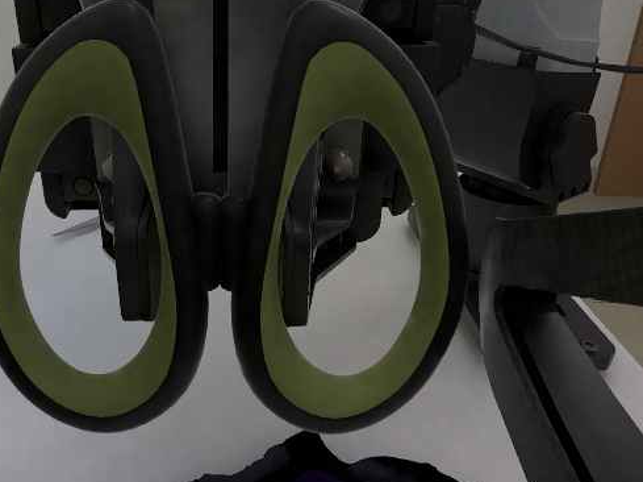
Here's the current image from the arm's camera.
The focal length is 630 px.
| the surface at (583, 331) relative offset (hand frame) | right 0.20 metres, down 0.14 metres and forward 0.23 metres |
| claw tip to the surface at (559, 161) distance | 0.30 metres |
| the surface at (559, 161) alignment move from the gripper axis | right 0.18 metres and down 0.04 metres |
